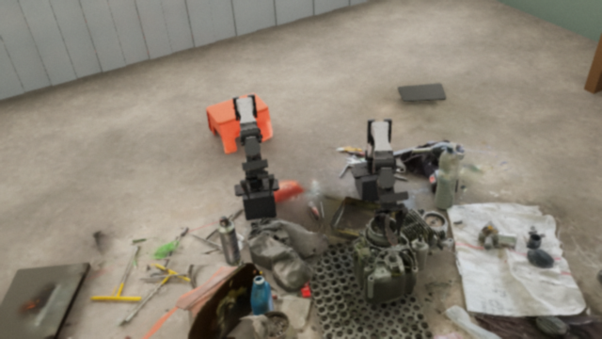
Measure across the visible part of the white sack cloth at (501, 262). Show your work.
Physical size: about 43.9 cm
Edges: (458, 270), (562, 251)
Size in pixels = sqrt((562 - 458)^2 + (270 - 251)^2) = 106 px
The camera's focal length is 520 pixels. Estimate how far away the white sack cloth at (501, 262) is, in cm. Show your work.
Depth = focal length * physical size / size in pixels = 520 * 43.9 / 106 = 215.4 cm
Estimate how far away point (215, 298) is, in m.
1.80
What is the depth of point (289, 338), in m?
1.74
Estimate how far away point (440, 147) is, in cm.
232.6
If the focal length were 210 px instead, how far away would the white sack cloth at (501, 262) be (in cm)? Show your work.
Depth = focal length * physical size / size in pixels = 210 * 43.9 / 106 = 87.0 cm
